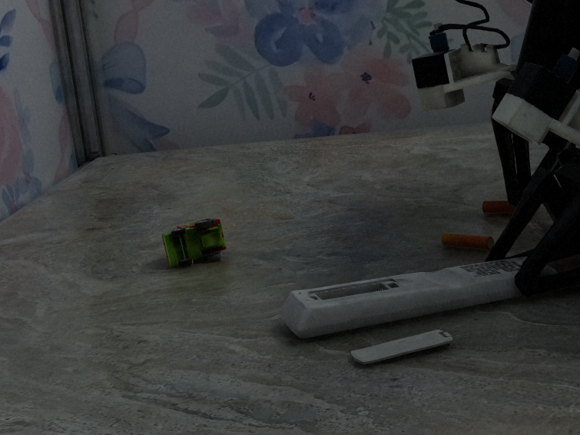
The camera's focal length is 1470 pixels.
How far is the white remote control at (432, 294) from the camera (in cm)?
97.2
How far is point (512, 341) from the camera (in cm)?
90.5
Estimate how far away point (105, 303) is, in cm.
108.8
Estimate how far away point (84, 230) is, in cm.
133.3
